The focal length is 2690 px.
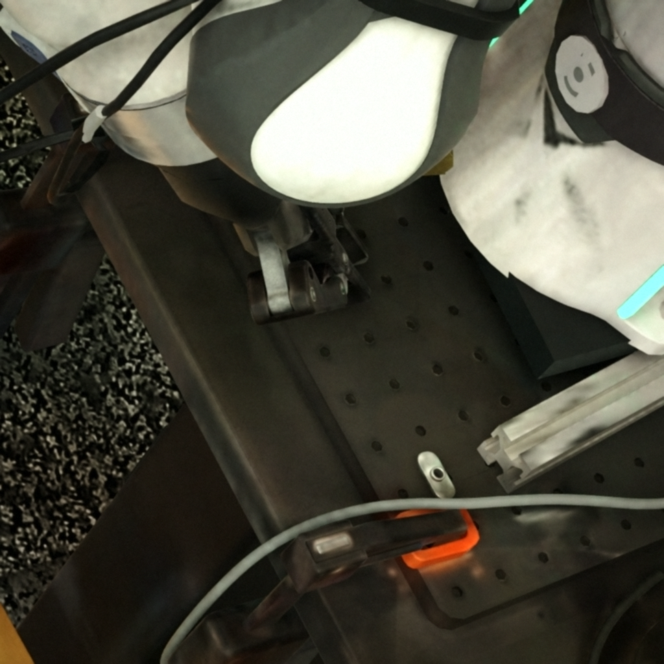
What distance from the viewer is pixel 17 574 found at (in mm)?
2063

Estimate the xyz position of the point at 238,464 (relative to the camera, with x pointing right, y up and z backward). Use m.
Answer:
(-0.042, -0.059, -1.206)

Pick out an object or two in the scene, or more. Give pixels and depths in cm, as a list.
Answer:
- silver aluminium profiles (532, 450): 121.6 cm

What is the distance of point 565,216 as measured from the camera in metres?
1.218

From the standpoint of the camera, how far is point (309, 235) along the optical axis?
1161 mm

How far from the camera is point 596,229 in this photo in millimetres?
1217

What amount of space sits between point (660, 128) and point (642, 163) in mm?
30

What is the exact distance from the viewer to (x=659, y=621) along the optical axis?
1235 millimetres

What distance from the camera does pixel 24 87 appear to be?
946 mm

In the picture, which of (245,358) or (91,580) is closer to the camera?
(245,358)

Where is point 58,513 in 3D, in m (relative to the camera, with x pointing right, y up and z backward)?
(-0.213, -0.142, -2.102)

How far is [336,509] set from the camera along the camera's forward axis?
3.949 ft

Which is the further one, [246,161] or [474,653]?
[474,653]

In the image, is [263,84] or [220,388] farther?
[220,388]

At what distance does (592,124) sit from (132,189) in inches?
8.60

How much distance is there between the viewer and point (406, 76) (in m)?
0.892

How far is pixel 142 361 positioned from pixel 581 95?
3.503 feet

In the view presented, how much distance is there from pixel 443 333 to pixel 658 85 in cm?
17.8
